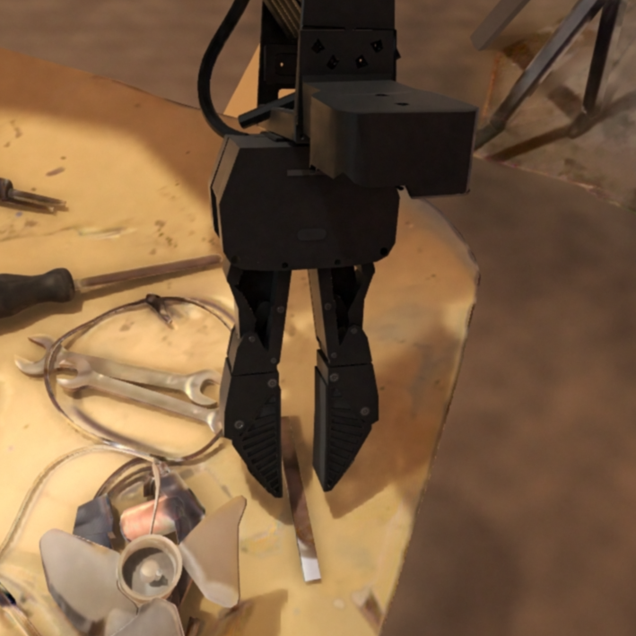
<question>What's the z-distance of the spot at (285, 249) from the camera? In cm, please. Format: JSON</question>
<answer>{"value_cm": 29.7}</answer>
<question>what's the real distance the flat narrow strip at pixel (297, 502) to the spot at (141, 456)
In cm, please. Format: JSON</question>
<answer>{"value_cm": 9.3}</answer>
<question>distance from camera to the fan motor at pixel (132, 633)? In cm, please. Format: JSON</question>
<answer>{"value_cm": 28.0}</answer>
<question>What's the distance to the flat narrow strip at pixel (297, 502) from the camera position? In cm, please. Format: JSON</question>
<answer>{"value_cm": 38.3}</answer>
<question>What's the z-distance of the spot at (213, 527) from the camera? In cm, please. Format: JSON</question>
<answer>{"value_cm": 29.8}</answer>
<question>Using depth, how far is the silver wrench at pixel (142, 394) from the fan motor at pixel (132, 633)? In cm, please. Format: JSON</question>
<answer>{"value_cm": 14.9}</answer>
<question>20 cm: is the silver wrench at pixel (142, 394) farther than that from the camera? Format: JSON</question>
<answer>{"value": true}</answer>
